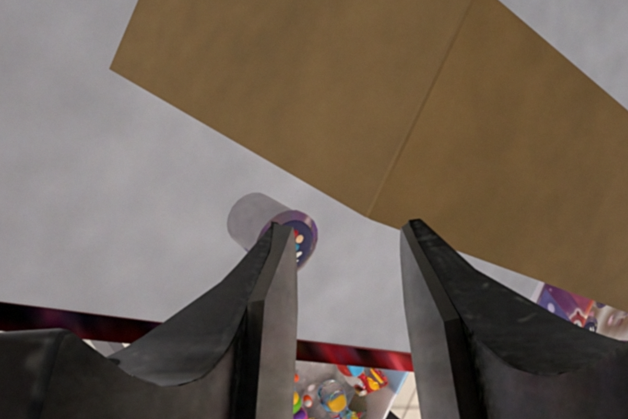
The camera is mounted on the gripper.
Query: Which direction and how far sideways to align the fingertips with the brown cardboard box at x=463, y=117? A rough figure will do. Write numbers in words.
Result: right four centimetres
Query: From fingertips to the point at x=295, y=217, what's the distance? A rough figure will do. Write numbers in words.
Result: twenty-nine centimetres
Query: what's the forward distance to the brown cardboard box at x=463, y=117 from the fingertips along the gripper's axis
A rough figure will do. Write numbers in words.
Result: seven centimetres
